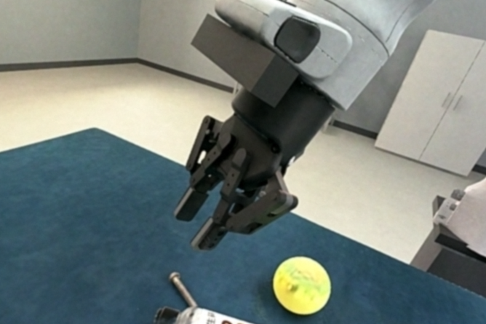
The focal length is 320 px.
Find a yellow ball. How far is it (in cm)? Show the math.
Pixel: (303, 278)
Endpoints: (273, 285), (330, 285)
Apparent span = 330 - 273 = 57 px
Real span ≈ 6.6 cm
Depth = focal length × real span / apparent span = 320 × 6.6 / 57 = 37.1 cm
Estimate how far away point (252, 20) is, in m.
0.191
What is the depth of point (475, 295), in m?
0.501
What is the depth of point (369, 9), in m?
0.206
